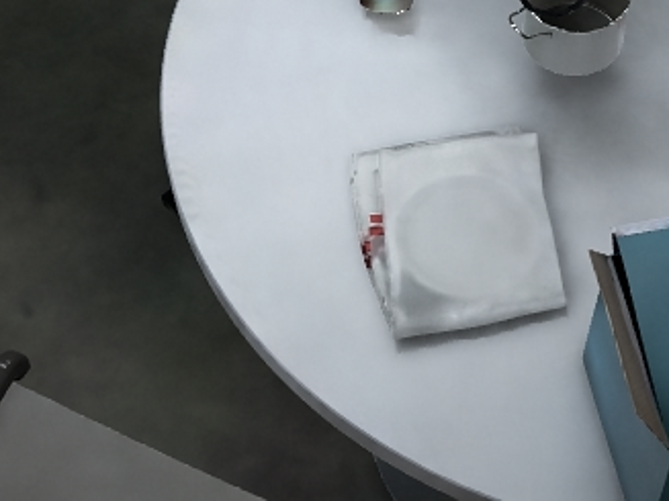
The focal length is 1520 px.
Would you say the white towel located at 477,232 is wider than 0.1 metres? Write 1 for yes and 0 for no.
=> 1
